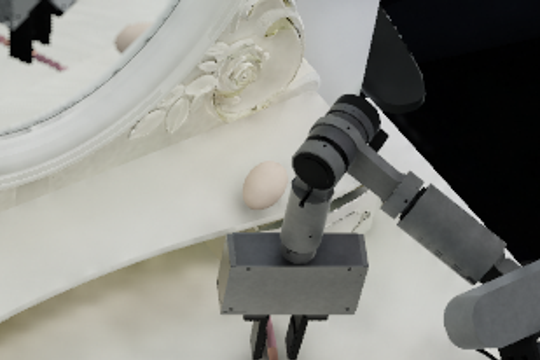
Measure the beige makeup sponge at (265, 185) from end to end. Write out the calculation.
Real size: about 5.5 cm
Edges: (265, 160), (265, 209)
Size in the image = 209 - 160 = 49 px
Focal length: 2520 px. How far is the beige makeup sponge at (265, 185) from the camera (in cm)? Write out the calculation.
Depth = focal length * real size / size in the image = 2520 * 5.5 / 49 = 282.9 cm
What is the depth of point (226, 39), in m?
2.67
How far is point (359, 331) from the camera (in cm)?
274.1
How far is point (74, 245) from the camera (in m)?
2.66
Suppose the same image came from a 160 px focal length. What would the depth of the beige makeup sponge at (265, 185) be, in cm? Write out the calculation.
Depth = focal length * real size / size in the image = 160 * 5.5 / 49 = 18.0 cm
